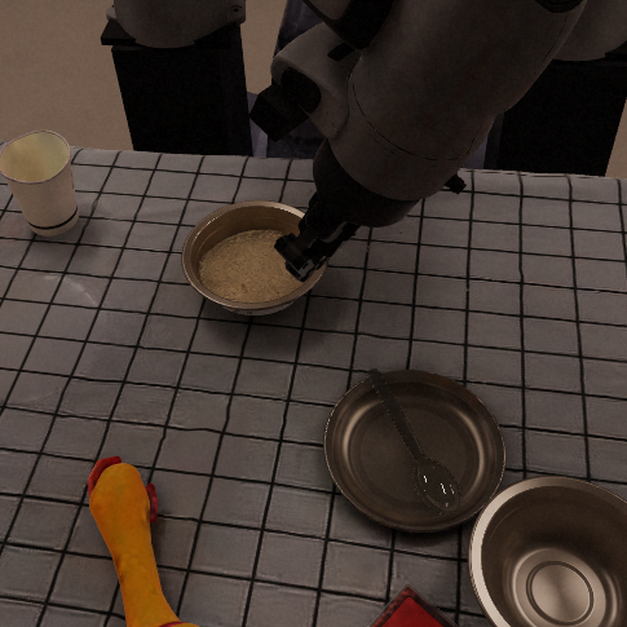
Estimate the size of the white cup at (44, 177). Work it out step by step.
True size ~ 10.3 cm
Opposite edges: (21, 135), (72, 226)
Apparent size = sqrt((72 - 21)**2 + (226 - 135)**2) = 104 px
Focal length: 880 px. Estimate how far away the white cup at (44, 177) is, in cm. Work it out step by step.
Distance from the camera = focal length * true size / apparent size = 880 * 10.3 / 104 = 87.2 cm
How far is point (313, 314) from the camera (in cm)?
79.3
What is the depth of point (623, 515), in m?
0.60
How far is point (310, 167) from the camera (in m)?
0.93
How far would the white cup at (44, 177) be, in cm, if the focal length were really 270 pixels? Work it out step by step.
Distance from the camera = focal length * true size / apparent size = 270 * 10.3 / 104 = 26.7 cm
